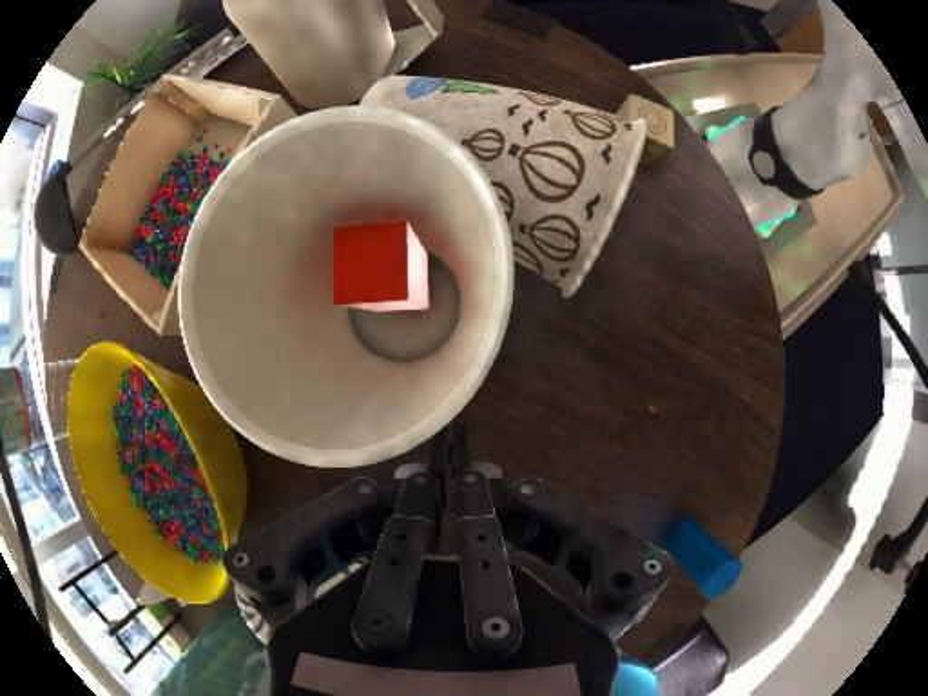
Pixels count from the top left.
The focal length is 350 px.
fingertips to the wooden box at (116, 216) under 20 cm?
no
